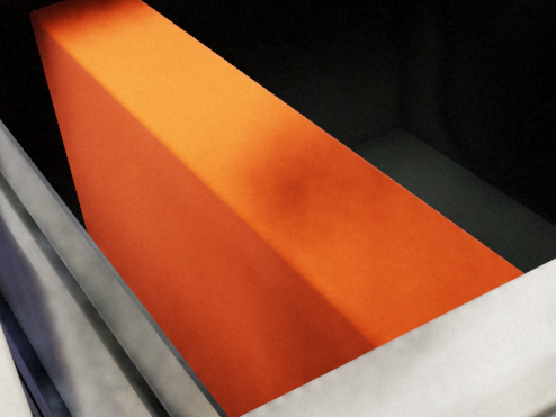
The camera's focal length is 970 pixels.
Is it the case that the surface at [422, 110] lies farther from the camera than the surface at [164, 156]? (yes/no)

yes

Distance from camera to the surface at [301, 56] minus distance to the surface at [68, 224]: what is it (cm)? Leave out the unit.

36.4

Looking at this photo, what's the depth of the surface at [29, 220] (cm)? Leave out the unit.

33.6

In terms of depth, which comes first from the camera: the surface at [280, 103] or the surface at [186, 18]?

surface at [280, 103]

The surface at [29, 220] is how far from the surface at [164, 156] (cm)? Leave out the unit.

5.3

Measure the surface at [280, 103] to the surface at [186, 18], straight line. I need it in cm. Leave out the unit.

26.5

